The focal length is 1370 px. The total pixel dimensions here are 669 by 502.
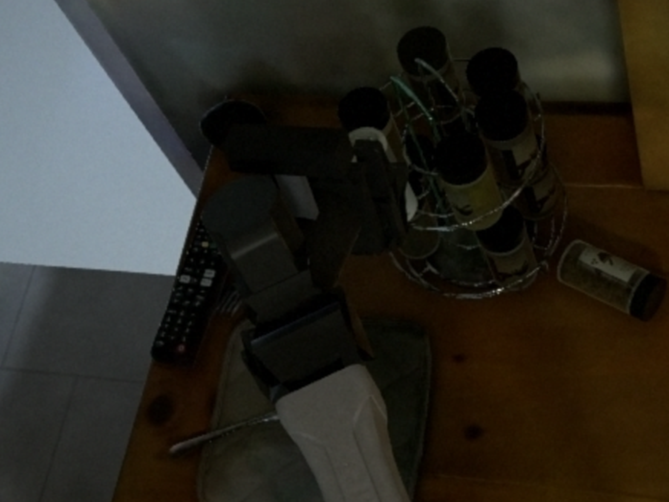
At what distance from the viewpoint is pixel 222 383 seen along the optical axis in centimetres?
133.8

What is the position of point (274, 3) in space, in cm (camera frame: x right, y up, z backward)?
(-5.9, 24.3, -135.1)

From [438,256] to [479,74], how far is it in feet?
0.81

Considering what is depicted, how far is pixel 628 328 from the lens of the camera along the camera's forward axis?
126.0 cm

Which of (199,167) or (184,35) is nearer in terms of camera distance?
(184,35)

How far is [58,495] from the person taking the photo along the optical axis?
234.7cm

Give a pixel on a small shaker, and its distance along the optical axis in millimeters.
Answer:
(613,279), 1241 millimeters

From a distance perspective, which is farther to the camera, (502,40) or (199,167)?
(199,167)

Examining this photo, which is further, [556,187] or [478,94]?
[556,187]

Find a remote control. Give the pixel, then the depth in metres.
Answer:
(169,340), 1.359 metres

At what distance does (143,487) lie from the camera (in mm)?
1317

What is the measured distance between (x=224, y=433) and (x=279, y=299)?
15.23 inches

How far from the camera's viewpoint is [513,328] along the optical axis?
1.29 meters

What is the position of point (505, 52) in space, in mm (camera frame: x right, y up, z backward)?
(143, 166, -1151)

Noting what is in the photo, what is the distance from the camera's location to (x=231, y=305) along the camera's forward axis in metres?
1.38

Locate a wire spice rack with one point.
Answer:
[464, 268]

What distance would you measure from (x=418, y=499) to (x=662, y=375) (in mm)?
244

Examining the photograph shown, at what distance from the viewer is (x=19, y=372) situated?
2486 millimetres

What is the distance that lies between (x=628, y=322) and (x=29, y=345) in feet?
4.91

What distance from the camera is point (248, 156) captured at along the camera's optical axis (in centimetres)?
98.4
